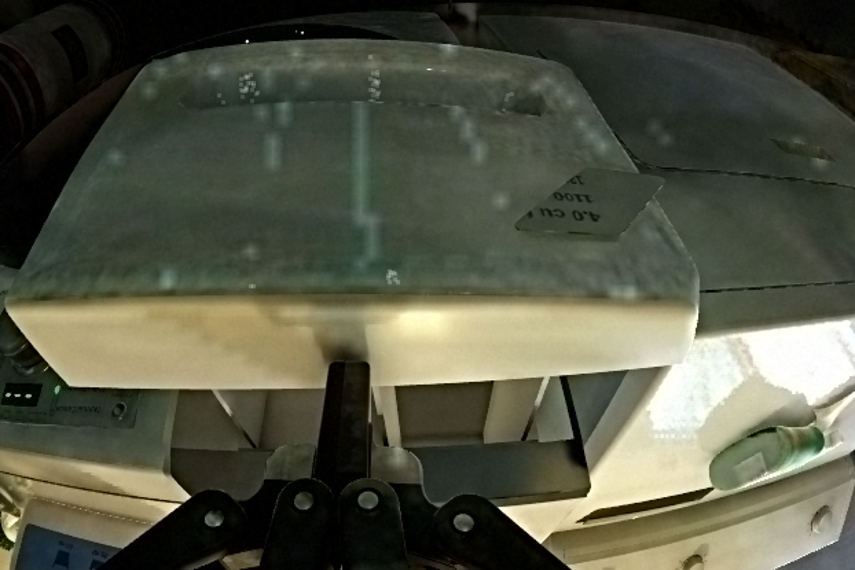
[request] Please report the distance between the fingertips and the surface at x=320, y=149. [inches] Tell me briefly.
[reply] From the end effector fingertips to the surface at x=320, y=149 it is 3.0 inches.
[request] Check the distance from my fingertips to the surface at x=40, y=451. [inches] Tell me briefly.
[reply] The surface at x=40, y=451 lies roughly 8.5 inches from the fingertips.
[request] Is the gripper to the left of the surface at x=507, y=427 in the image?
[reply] yes
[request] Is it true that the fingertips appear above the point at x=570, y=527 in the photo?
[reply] Yes.
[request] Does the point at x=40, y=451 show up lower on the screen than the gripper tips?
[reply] Yes.
